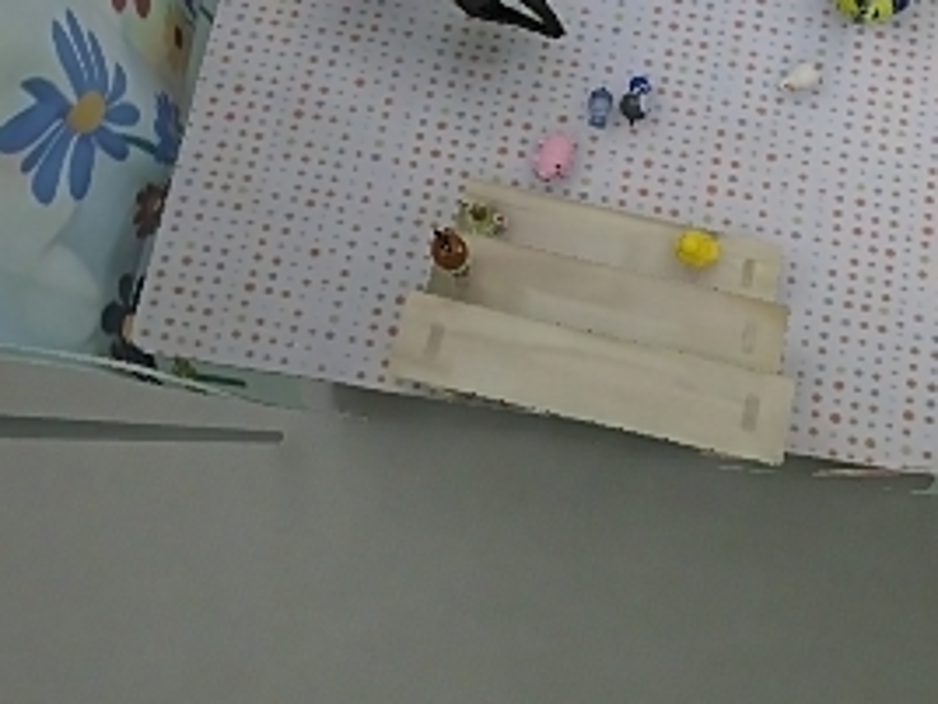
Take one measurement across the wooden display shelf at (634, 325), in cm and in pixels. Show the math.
Real span ≈ 29.9 cm
Endpoints: (427, 280), (779, 357)
Span in pixels = √((779 - 427)² + (357 - 280)²) = 360 px
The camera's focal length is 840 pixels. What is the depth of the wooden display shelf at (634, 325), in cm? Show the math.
Depth = focal length · real span / span in pixels = 840 · 29.9 / 360 = 69.8 cm
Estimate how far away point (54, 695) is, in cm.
142.2
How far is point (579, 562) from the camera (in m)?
1.462
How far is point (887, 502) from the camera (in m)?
1.480
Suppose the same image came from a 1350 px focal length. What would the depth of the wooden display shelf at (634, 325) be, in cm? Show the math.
Depth = focal length · real span / span in pixels = 1350 · 29.9 / 360 = 112.1 cm
